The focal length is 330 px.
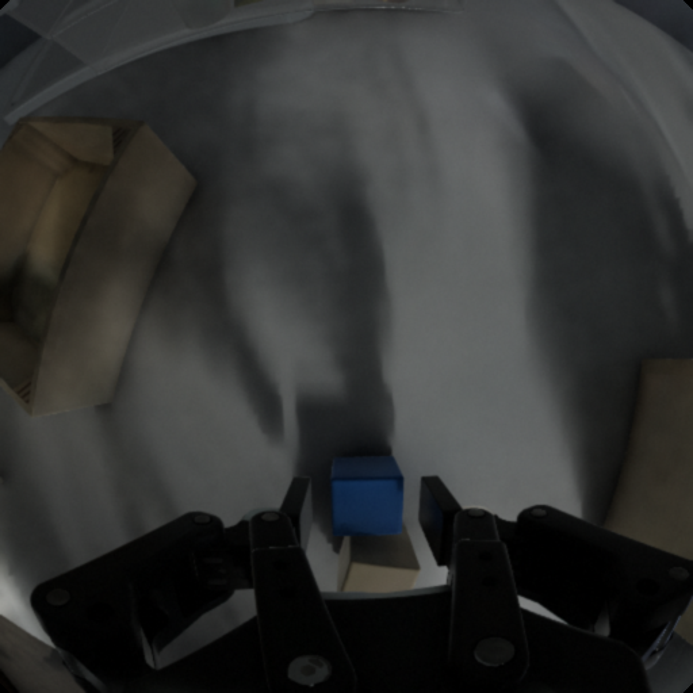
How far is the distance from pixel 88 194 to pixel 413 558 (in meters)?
0.271

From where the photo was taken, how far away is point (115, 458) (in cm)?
15.3

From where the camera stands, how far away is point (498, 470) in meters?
0.154

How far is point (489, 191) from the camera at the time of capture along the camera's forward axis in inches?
6.16

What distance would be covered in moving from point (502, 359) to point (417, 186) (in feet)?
0.324

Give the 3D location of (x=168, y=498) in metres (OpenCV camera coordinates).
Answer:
(-0.098, 0.084, 0.153)

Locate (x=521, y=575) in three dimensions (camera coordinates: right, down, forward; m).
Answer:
(0.051, 0.067, 0.072)

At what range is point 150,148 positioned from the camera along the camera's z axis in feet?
0.355

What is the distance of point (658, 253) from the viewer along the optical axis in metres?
0.156

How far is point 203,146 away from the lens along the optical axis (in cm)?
15.7

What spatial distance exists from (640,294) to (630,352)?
0.041m

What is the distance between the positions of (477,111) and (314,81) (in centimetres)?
10.1

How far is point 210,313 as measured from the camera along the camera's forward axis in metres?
0.155

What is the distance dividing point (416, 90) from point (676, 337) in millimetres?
245

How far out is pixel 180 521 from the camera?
2.94 inches

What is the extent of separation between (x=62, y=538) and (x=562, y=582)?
0.961 ft

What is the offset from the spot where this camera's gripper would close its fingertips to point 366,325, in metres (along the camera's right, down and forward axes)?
(0.001, -0.073, 0.025)

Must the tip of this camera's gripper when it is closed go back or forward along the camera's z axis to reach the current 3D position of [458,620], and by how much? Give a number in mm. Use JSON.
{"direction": "back", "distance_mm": 91}

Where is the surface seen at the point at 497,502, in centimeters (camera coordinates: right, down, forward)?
(8.1, 8.4, 15.3)

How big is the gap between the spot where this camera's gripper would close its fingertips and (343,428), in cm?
3.6

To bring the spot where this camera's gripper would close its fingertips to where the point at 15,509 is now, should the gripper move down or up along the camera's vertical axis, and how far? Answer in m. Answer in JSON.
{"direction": "down", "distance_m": 0.071}

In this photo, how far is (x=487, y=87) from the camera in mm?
158
